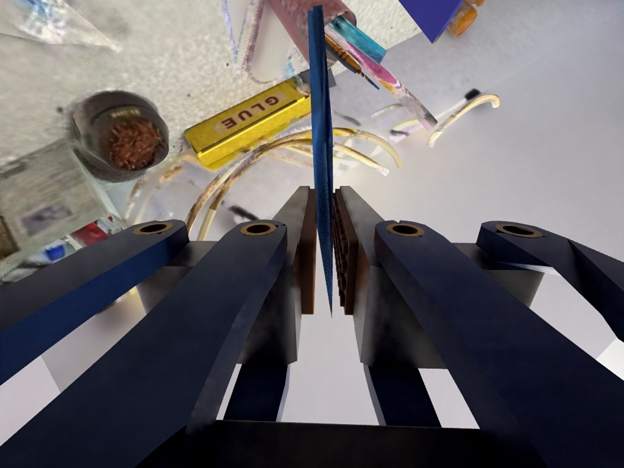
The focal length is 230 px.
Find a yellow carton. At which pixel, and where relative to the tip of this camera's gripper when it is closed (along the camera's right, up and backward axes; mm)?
[234,130], offset (-109, 131, -214)

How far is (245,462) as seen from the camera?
0.049 feet

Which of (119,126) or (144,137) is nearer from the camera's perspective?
(119,126)

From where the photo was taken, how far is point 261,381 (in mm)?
43

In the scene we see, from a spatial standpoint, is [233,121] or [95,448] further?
[233,121]

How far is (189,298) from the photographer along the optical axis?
0.075 feet

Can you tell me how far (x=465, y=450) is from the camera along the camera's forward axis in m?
0.02

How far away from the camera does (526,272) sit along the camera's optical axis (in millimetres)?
36

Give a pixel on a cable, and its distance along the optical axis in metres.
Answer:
(247, 163), 0.202 metres

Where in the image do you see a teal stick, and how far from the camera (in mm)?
[350, 32], 211 mm

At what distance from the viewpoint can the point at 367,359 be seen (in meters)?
0.04

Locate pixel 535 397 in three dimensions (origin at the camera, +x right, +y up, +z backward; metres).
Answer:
(0.014, -0.010, -0.014)

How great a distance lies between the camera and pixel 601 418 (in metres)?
0.01

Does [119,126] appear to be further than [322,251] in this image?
Yes

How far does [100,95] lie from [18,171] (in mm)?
113

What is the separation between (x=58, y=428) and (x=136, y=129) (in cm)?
27.8

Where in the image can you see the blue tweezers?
(315, 45)

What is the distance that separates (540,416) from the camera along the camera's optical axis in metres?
0.01

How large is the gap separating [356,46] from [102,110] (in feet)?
0.78

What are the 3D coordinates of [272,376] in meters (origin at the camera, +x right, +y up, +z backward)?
(-0.008, -0.027, -0.044)
